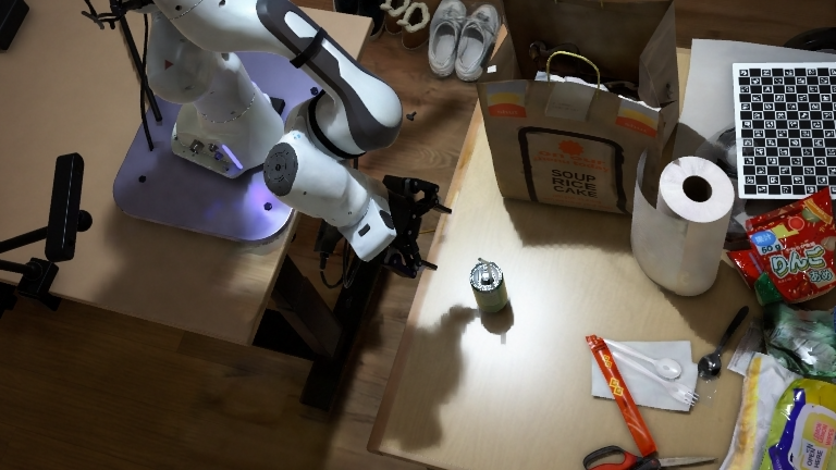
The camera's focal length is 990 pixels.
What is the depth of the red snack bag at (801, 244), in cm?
165.7
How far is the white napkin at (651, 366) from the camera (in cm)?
169.1
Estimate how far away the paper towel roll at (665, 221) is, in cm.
161.9
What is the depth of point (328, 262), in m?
2.70
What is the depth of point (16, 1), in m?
2.14
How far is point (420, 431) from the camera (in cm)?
167.7
